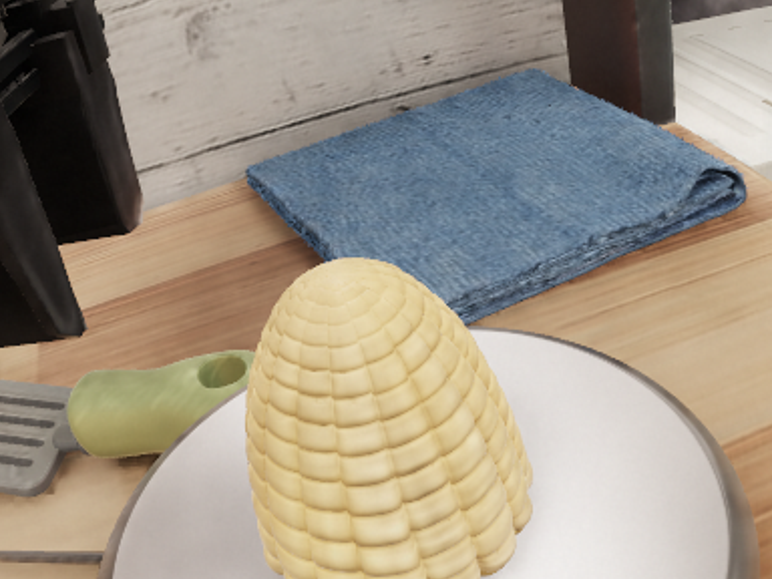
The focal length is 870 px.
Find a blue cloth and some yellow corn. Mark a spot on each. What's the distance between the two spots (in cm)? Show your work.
Blue cloth: pixel (497, 226), depth ≈ 20.9 cm
Yellow corn: pixel (342, 447), depth ≈ 8.8 cm
Difference in the image plane ≈ 6.0 cm
Depth difference = 20.9 − 8.8 = 12.1 cm
Straight-line distance = √(difference in the image plane² + depth difference²) = √(6.0² + 12.1²) = 13.5 cm
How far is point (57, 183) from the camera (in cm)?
16.9
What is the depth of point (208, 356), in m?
0.169
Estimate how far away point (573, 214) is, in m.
0.206
